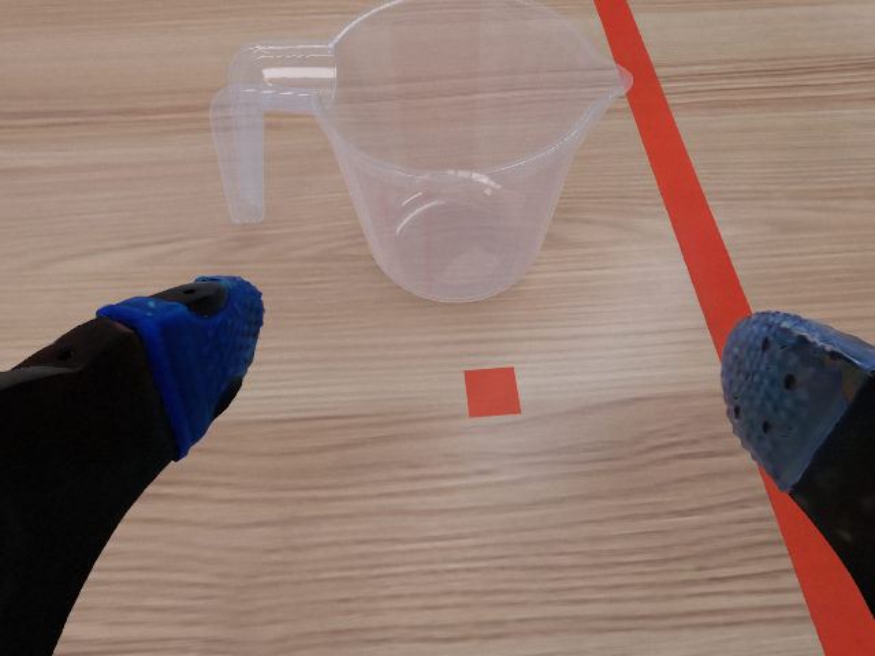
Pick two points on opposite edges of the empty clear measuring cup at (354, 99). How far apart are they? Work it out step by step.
Physical span ~ 12.0 cm
Opposite edges: (236, 53), (564, 183)
Span in pixels = sqrt((564 - 236)**2 + (183 - 53)**2) = 353 px
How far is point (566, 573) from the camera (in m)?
0.190
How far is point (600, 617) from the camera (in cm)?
18.3
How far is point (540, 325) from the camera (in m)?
0.238
